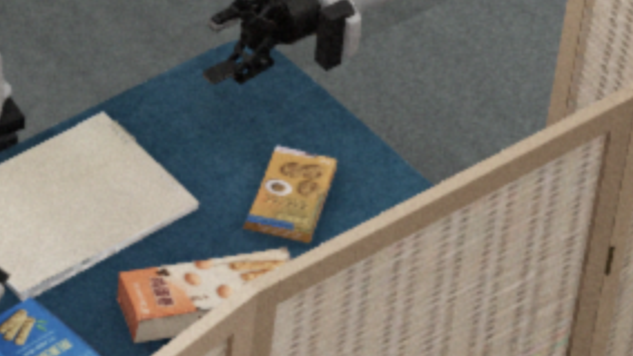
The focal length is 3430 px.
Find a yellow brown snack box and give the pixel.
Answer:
[304,183]

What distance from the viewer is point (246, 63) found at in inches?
176.37

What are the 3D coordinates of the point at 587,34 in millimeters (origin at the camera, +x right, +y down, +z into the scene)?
(340, -181, 4307)

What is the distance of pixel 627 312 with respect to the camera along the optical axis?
366.4 cm

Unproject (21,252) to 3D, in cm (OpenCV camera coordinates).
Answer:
(-38.4, 9.7, 448.1)

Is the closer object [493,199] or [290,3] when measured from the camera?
[493,199]

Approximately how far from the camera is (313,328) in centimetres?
325.5

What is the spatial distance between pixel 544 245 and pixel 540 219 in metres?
0.05

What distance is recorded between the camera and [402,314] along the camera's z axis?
3347 mm

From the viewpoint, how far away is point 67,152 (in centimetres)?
461.9

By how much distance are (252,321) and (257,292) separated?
38 millimetres

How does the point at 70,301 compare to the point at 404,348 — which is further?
the point at 70,301

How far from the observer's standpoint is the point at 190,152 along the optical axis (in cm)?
464.5

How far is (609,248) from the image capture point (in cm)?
352.0

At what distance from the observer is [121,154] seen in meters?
4.62

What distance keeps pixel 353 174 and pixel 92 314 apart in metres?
0.44

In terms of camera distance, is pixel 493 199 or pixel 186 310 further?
pixel 186 310

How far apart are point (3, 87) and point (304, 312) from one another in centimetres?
150.1
